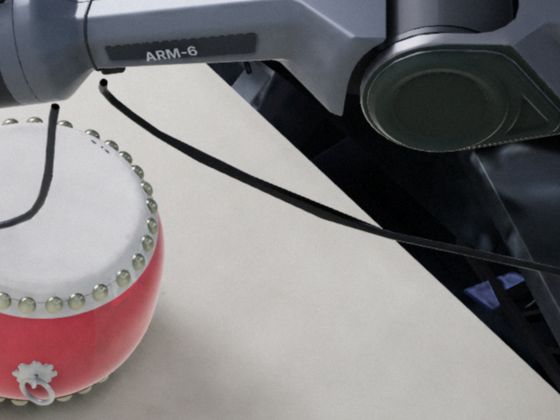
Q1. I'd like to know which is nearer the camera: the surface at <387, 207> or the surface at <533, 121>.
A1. surface at <533, 121>

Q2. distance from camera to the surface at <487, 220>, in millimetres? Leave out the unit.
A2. 1025

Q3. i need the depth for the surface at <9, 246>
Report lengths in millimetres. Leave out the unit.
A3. 790

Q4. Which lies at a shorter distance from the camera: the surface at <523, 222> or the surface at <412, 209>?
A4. surface at <523, 222>

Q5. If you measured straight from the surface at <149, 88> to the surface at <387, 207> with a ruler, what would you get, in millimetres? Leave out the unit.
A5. 360

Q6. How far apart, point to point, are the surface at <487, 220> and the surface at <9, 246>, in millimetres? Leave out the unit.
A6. 355

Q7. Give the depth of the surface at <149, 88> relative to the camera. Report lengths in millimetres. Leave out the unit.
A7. 1012

